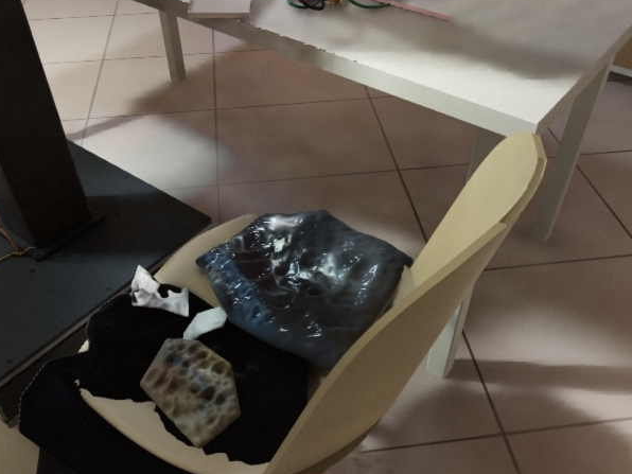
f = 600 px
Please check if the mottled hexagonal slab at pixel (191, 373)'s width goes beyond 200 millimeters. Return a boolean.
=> false
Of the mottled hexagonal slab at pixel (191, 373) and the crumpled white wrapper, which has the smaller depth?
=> mottled hexagonal slab
